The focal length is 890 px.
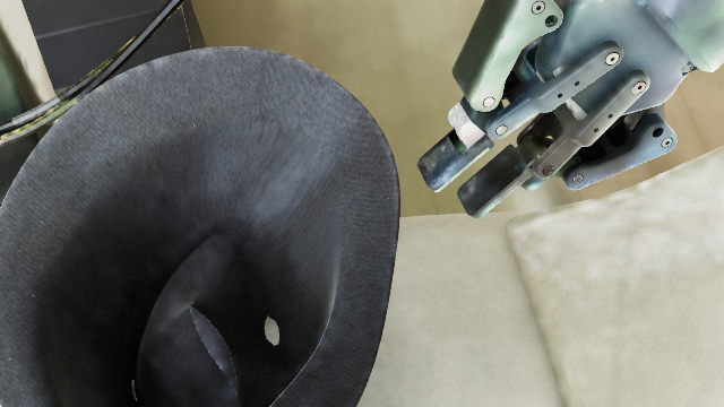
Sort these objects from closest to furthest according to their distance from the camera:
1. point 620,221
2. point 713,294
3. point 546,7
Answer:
point 546,7 < point 713,294 < point 620,221

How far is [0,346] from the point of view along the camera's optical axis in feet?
1.505

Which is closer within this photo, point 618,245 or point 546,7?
point 546,7

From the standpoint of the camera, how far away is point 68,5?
1.021 meters

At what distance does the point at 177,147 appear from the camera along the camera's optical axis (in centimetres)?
56.2

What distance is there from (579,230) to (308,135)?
194 millimetres

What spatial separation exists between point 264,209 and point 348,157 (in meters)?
0.092

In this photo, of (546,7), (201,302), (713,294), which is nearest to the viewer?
(546,7)

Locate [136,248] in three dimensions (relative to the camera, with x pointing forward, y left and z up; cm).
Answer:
(57.6, 14.6, -2.9)

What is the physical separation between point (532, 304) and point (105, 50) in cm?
65.6

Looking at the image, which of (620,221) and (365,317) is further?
(620,221)

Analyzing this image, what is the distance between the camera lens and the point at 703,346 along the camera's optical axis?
500 mm

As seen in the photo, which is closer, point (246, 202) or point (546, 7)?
point (546, 7)

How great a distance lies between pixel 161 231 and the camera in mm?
593

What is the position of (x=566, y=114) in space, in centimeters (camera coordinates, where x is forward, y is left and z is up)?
(42.8, -9.8, 4.3)

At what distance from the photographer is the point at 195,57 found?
1.781 ft

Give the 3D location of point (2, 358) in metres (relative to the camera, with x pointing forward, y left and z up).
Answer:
(0.456, 0.184, -0.080)

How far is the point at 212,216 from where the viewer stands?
61.7cm

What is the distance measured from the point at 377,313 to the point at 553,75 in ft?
0.528

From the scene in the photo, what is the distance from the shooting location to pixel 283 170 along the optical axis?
59.1cm

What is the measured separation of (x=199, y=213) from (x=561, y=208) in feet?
0.832

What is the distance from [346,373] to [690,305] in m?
0.206

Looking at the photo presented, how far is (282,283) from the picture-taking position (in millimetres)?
591
